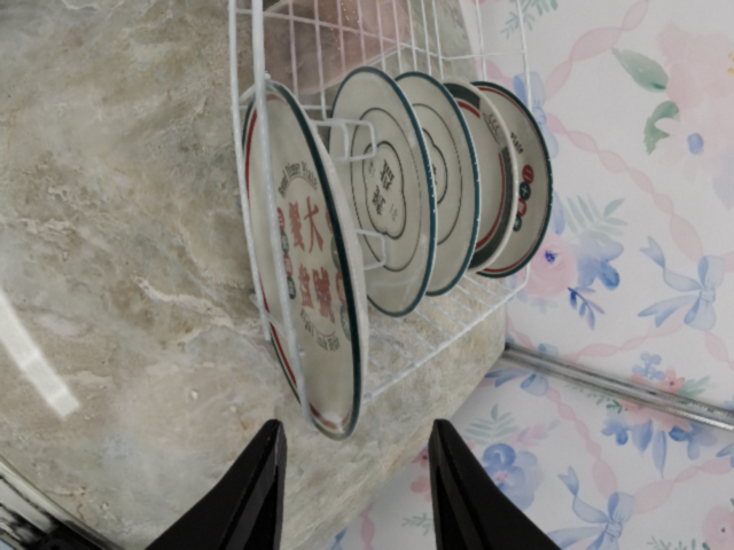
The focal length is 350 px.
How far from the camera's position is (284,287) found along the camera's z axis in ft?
0.551

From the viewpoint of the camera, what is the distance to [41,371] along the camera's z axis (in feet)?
0.541

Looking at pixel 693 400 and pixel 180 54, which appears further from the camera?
pixel 693 400

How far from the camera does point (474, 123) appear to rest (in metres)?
0.258

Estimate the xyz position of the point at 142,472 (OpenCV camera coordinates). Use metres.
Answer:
(-0.199, 0.176, 0.228)

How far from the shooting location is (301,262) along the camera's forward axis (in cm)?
21.4

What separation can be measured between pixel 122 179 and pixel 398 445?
495 millimetres

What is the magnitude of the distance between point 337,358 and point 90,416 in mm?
211

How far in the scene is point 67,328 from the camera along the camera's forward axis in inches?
7.02

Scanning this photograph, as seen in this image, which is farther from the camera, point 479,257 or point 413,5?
point 413,5

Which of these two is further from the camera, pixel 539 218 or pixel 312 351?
pixel 539 218

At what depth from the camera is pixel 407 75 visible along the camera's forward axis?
226mm

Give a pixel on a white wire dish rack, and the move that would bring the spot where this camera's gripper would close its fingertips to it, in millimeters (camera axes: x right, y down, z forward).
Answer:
(264,78), offset (-44, -139, 38)

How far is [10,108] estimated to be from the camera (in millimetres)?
119

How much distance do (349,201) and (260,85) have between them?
0.556 ft

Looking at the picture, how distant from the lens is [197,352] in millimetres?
256

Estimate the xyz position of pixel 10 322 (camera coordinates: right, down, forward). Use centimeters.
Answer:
(-24.3, 3.3, 14.6)

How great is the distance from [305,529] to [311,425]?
327 millimetres
